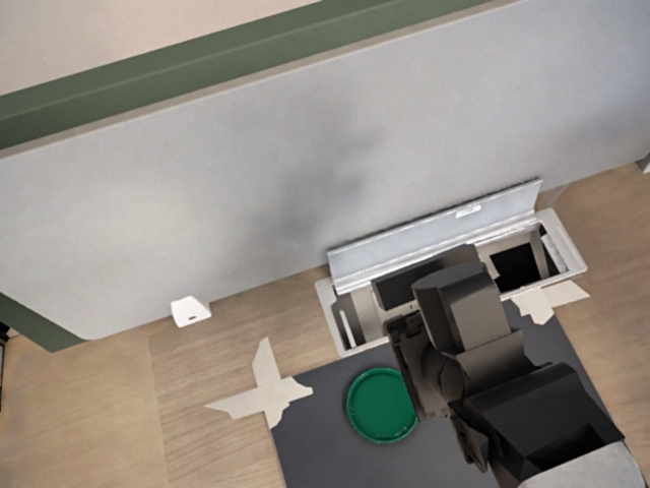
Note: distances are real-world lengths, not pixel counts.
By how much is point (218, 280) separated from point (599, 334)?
49.9 cm

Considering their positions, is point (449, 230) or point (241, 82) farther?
point (449, 230)

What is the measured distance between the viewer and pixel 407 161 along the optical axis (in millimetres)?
635

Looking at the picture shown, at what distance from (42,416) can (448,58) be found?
2.188ft

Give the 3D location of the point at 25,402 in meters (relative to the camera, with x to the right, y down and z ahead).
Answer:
(-0.398, 0.210, 0.767)

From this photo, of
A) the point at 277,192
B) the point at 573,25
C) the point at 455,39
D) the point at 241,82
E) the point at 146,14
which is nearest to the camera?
the point at 241,82

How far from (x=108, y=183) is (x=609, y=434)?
42.6 centimetres

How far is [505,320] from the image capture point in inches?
15.40

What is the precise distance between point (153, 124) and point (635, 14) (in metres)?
0.450

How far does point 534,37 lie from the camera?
52.0cm

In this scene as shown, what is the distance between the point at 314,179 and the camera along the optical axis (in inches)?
23.88

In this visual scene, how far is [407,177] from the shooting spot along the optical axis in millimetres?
666

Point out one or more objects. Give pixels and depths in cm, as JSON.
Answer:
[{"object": "outlet box lid", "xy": [377, 257], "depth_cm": 79.5}]

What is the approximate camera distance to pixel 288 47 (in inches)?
17.73

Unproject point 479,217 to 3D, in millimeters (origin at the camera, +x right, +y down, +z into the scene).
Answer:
(214, -37, 797)

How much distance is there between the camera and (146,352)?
785mm

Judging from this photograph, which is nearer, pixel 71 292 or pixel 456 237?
pixel 71 292

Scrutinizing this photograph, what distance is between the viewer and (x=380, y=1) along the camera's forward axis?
445 mm
